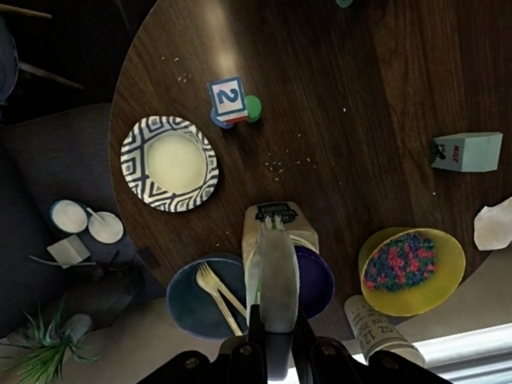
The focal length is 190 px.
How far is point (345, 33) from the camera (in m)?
0.29
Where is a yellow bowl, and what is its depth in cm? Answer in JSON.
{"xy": [445, 249], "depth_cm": 34.1}
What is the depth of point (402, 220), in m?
0.38
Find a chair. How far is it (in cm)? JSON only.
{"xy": [7, 44], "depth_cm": 78.0}
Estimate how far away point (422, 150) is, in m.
0.34
